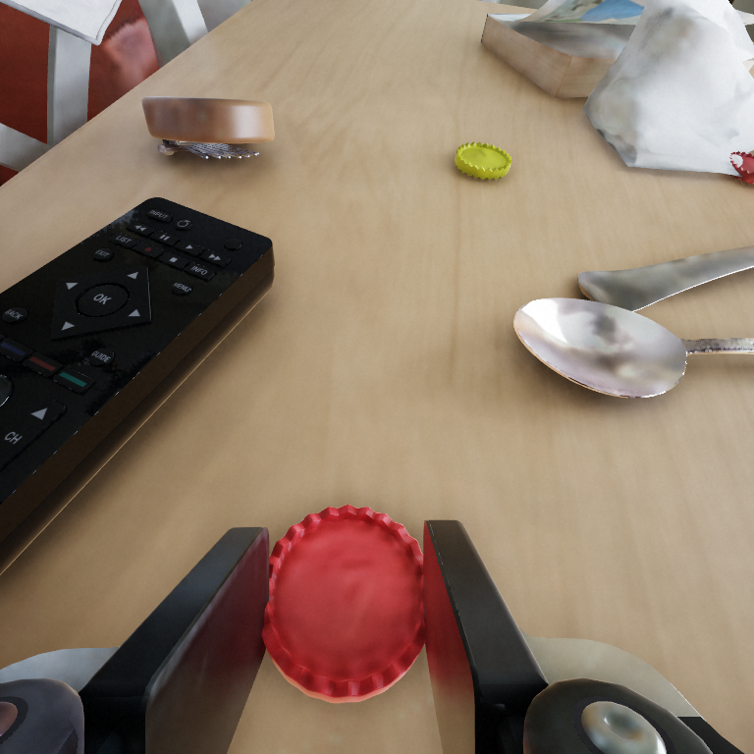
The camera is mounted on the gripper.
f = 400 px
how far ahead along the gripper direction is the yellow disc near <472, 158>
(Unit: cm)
It's 16.2 cm.

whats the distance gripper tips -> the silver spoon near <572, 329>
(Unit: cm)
Close to 12.9 cm.

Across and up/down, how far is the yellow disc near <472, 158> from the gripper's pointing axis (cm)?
Go 6.1 cm to the right and 16.1 cm up.

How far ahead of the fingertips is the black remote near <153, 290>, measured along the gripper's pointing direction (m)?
0.051 m from the fingertips.

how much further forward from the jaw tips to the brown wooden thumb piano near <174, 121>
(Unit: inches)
4.6 in in the pointing direction.

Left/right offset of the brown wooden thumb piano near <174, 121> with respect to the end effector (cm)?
Around 8.9 cm to the left.

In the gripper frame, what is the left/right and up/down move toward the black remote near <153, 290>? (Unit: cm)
The in-plane displacement from the gripper axis to the black remote near <153, 290> amounts to 6.3 cm to the left and 6.2 cm up.

